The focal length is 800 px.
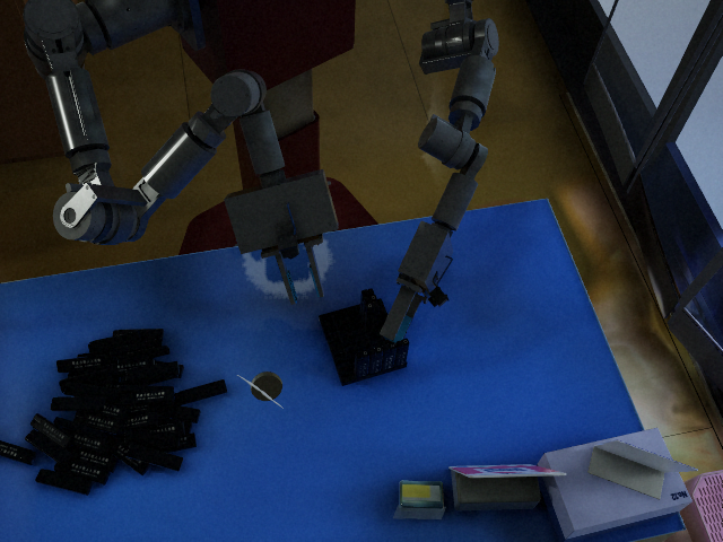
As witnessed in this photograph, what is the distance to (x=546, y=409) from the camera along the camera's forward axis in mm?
1229

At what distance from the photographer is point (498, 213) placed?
56.08 inches

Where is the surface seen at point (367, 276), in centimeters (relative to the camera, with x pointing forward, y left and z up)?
(134.7, -1.0, -0.9)

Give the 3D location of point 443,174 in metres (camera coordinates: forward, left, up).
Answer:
(2.627, -0.269, 0.317)

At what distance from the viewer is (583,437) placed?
1.207 m

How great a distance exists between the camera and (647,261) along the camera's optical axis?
2396mm

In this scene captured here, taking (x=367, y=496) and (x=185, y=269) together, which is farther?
(x=185, y=269)

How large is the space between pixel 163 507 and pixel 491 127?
1954 mm

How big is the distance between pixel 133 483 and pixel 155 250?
1.372m

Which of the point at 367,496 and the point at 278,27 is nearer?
the point at 367,496

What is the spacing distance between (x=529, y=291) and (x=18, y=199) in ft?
5.970

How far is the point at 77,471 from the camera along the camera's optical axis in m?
1.142

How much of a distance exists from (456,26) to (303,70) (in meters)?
0.284

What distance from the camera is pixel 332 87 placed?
2820mm

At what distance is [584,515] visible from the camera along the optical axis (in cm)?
106.7

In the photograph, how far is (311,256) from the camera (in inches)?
45.45

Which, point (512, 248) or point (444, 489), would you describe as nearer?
point (444, 489)
